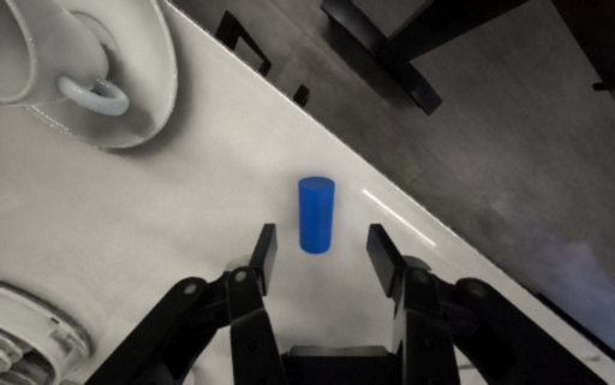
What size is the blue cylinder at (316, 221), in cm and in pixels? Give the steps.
True size ≈ 6.5 cm
Edges: (316, 177), (316, 253)
Size in the image = 253 − 177 = 76 px
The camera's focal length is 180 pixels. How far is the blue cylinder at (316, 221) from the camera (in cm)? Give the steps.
Depth = focal length × true size ÷ size in the image = 180 × 6.5 ÷ 76 = 15.4 cm
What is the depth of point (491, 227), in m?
1.182
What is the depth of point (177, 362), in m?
0.068
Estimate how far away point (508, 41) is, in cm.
79.0
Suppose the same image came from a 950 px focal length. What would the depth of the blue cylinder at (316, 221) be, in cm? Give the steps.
Depth = focal length × true size ÷ size in the image = 950 × 6.5 ÷ 76 = 81.2 cm
